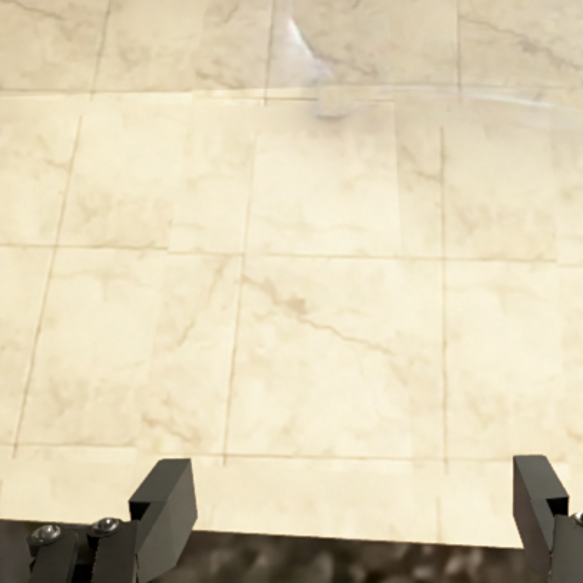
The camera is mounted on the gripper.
Prompt: Is pixel <569, 545> at a shallower depth than pixel <553, 480>?
Response: Yes

Prompt: Taking 40 centimeters as the threshold, is pixel <517, 510> beyond it from the camera?
Response: No

Prompt: Which of the two, pixel <537, 569> or pixel <166, 467>, is further from the camera?
Response: pixel <166, 467>

Prompt: Say the depth of pixel <89, 553>. Use cm. No need to be exact. Just the number.
Response: 14

Prompt: How far off is pixel <72, 535> from whoever took this picture? Use cm. No need to be exact. Just the number.
Response: 14

